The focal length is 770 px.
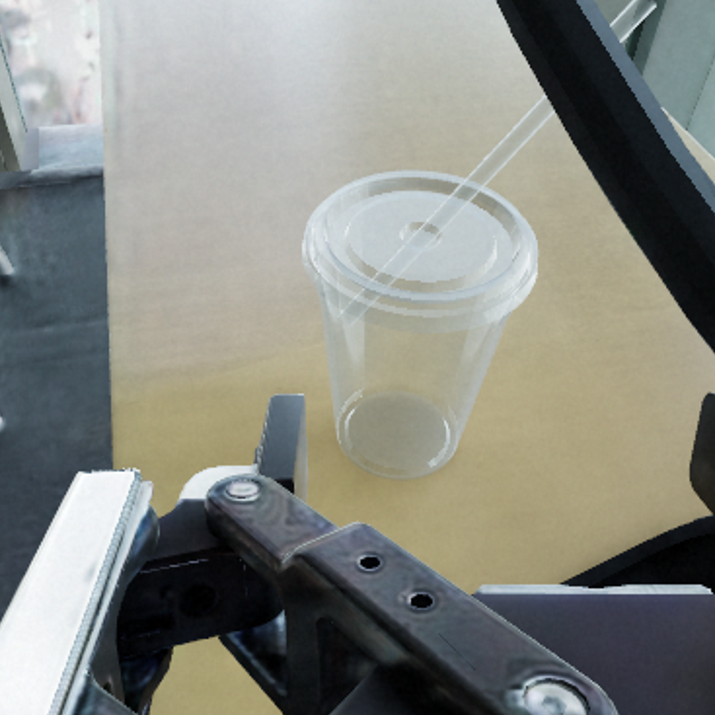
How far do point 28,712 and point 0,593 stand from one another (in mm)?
1195

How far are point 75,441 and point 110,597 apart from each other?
4.303ft

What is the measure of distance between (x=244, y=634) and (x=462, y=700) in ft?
0.176

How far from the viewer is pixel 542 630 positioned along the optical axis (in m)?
0.090

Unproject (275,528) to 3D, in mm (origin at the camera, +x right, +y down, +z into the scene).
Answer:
(-11, 23, 104)

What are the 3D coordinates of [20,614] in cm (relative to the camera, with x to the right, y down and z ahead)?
(-3.7, 2.8, 8.2)

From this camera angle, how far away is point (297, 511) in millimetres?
108

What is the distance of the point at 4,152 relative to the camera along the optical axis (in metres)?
1.781

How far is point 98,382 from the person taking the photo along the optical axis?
1.412 metres

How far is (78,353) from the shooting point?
146.3 centimetres

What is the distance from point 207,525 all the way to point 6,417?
1369mm

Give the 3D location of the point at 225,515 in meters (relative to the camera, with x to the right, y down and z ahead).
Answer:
(-0.019, 0.022, 0.108)

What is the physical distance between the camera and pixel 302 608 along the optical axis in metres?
0.094

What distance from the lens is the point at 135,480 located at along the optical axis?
109 mm

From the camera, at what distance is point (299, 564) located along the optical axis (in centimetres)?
9.2

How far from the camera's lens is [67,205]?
5.907 ft

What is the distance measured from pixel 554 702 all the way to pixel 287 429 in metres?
0.078
